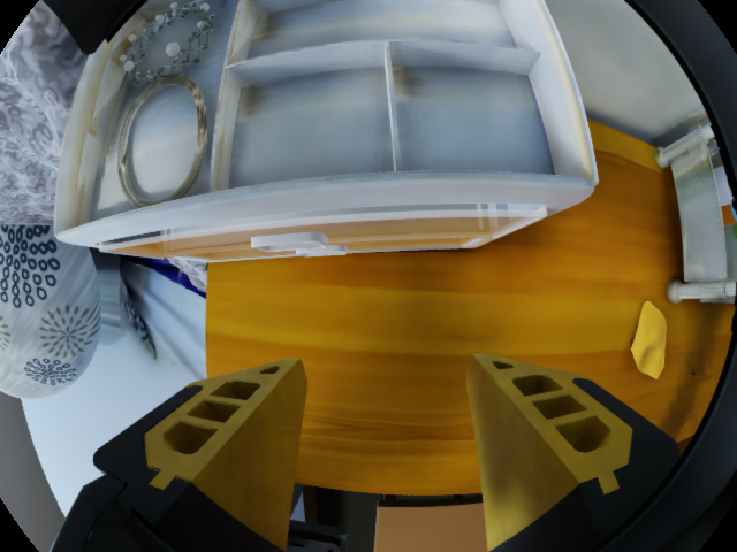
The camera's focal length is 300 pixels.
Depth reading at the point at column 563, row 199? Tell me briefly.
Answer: Close to 85 millimeters.
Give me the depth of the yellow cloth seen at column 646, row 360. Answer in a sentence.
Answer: Its depth is about 208 millimeters.
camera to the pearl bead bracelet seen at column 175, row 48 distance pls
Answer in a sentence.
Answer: It's about 89 millimeters away.
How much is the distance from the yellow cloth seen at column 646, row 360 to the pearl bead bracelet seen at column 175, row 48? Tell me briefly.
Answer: Somewhere around 452 millimeters.
